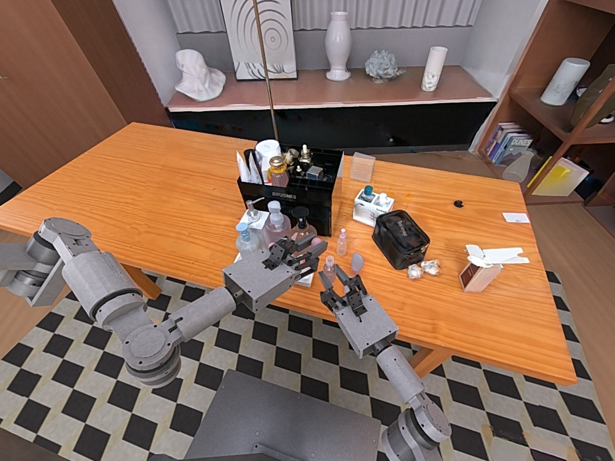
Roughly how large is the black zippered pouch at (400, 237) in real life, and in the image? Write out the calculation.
Real size ~ 19.8 cm
Edges: (383, 214), (419, 263)
Size in the image = sqrt((419 - 383)**2 + (263 - 214)**2) = 61 px
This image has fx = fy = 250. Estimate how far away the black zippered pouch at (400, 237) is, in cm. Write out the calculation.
Distance from the camera = focal length * real size / size in the image = 250 * 19.8 / 61 = 81.1 cm
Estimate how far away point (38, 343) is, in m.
1.419
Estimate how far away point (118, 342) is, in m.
1.420
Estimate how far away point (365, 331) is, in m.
0.498
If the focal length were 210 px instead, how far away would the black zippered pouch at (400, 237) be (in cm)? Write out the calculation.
Distance from the camera = focal length * real size / size in the image = 210 * 19.8 / 61 = 68.2 cm
